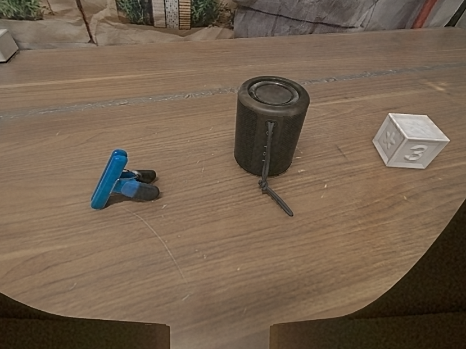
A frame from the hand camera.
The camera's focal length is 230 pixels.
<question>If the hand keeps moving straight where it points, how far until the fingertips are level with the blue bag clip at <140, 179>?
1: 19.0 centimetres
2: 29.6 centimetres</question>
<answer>1</answer>
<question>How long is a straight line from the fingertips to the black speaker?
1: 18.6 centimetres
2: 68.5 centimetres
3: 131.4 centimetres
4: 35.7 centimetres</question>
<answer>1</answer>
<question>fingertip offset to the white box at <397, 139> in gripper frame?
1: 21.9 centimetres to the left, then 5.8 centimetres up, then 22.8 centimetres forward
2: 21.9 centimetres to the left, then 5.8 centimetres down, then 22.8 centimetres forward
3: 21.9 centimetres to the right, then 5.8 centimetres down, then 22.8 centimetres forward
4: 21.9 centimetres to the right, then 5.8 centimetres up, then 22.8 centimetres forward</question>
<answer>4</answer>
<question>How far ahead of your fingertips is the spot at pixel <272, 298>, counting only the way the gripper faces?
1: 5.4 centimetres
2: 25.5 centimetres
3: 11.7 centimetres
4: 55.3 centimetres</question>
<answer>3</answer>
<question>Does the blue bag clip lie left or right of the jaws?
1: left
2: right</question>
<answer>1</answer>
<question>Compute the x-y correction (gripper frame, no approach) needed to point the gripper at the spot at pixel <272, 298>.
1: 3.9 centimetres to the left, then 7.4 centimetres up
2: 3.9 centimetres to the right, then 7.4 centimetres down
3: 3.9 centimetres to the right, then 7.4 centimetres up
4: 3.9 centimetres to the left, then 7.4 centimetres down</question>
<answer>2</answer>
